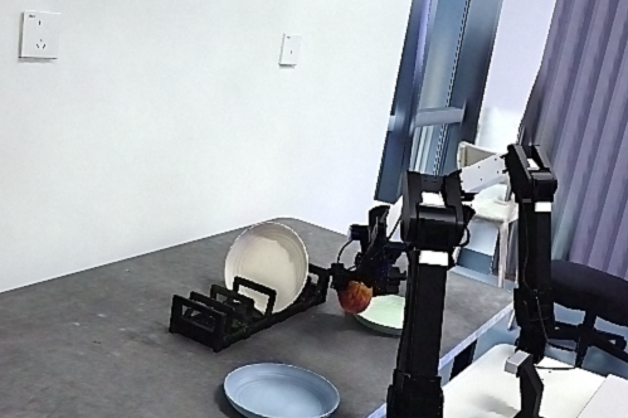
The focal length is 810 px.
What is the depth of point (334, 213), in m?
2.771
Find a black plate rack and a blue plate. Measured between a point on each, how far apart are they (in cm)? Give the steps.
Black plate rack: pixel (238, 321), depth: about 158.6 cm
Blue plate: pixel (283, 406), depth: about 135.4 cm
Difference across the image: about 16.6 cm
Depth difference = 158.6 - 135.4 = 23.2 cm
Total distance = sqrt(difference across the image^2 + depth difference^2) = sqrt(16.6^2 + 23.2^2) = 28.5 cm
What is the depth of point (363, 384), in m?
1.494
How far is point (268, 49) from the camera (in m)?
2.148
